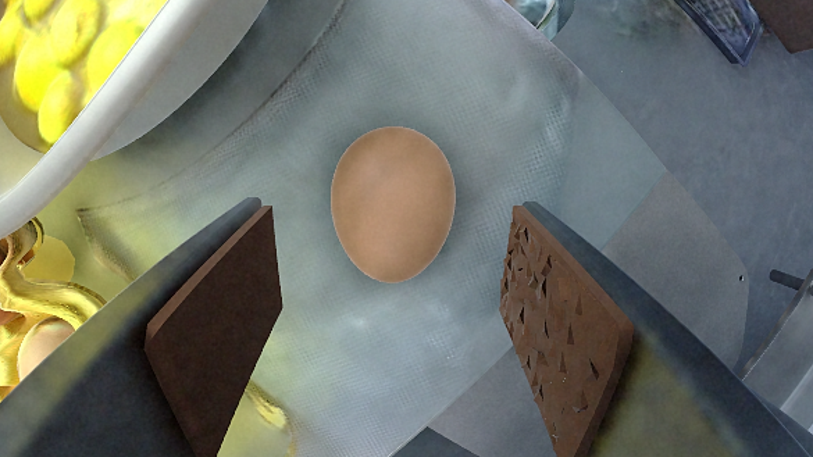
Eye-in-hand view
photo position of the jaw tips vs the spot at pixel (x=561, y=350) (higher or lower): higher
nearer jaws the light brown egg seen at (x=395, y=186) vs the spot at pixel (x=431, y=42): light brown egg seen at (x=395, y=186)
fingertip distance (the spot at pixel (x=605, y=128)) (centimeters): 11.9
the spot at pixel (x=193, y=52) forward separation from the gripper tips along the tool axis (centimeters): 3.9
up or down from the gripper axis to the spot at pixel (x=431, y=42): up
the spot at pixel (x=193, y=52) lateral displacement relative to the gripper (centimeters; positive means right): -6.0
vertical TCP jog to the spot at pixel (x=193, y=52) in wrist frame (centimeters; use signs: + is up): 5.2
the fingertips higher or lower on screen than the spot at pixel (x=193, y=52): lower
